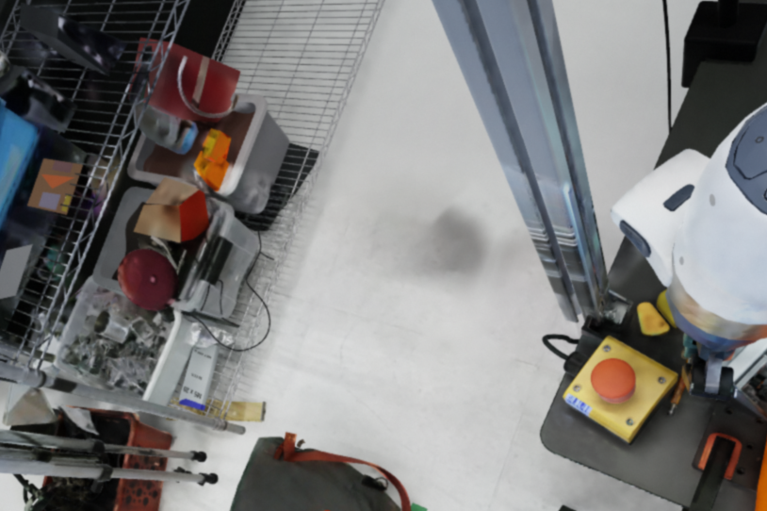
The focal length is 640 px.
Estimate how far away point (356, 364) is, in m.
1.66
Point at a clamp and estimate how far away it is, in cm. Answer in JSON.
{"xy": [726, 460], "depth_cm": 58.4}
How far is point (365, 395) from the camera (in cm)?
163.1
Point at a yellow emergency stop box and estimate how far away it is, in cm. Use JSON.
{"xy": [633, 387], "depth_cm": 58.0}
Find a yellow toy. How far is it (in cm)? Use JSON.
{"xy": [657, 321], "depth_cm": 66.1}
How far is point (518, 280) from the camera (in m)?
1.52
